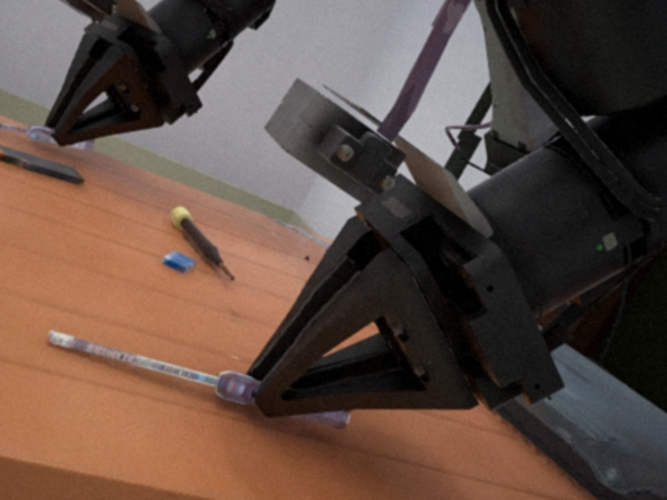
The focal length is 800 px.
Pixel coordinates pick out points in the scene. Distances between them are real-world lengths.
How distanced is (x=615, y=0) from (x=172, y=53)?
1.167ft

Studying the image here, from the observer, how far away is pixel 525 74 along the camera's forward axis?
1.007 ft

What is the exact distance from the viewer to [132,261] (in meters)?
0.429

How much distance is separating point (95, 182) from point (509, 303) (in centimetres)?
36.3

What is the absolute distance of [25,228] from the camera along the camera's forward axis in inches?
15.54

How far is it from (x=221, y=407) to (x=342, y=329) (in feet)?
0.195

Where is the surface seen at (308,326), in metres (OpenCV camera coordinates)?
(-0.010, 0.030, 0.310)

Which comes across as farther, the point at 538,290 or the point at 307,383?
the point at 307,383

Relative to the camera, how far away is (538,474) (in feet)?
1.396

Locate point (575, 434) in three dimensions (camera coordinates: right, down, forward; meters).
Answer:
(0.129, 0.101, 0.453)

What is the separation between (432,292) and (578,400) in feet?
0.840

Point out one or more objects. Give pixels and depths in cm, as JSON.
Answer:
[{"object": "dark handled screwdriver", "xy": [190, 228], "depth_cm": 52.4}, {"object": "purple screwdriver", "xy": [226, 380], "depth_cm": 31.3}, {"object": "black laptop", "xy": [543, 442], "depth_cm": 45.8}]

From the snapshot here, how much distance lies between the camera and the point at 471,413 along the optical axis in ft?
1.535

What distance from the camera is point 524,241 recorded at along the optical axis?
0.302 m

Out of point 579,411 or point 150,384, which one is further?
point 579,411

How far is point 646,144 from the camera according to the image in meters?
0.307

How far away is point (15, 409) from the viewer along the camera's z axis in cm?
23.7
